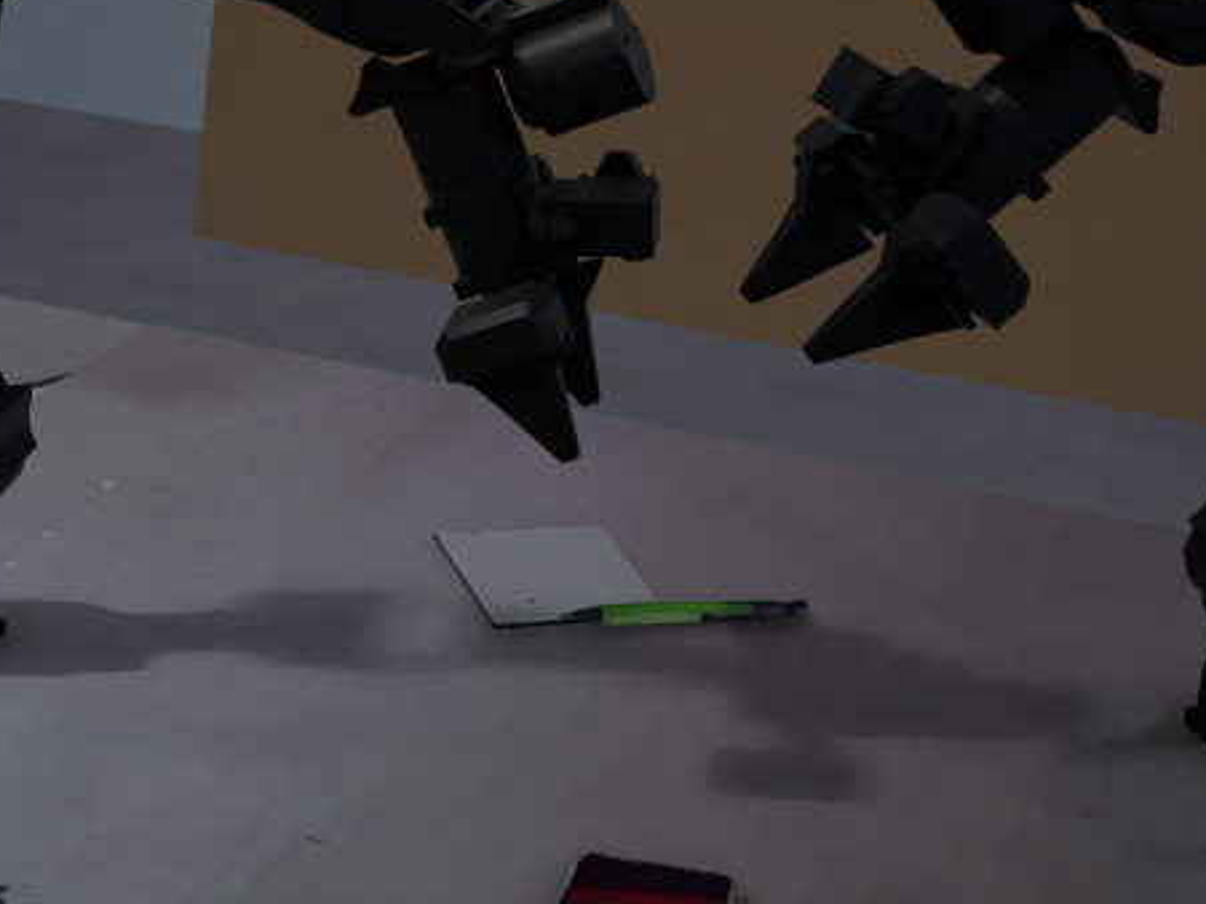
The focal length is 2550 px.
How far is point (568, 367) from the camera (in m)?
1.396
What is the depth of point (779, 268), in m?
1.299
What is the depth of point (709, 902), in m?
1.234
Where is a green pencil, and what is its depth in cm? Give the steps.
Position in the image: (637, 611)
Opposite edges: (559, 615), (807, 609)
Size in pixels = √((807 − 559)² + (615 − 609)²) = 248 px
True size ≈ 15.4 cm
Distance from the camera = focal length × true size / size in pixels = 2550 × 15.4 / 248 = 158.3 cm
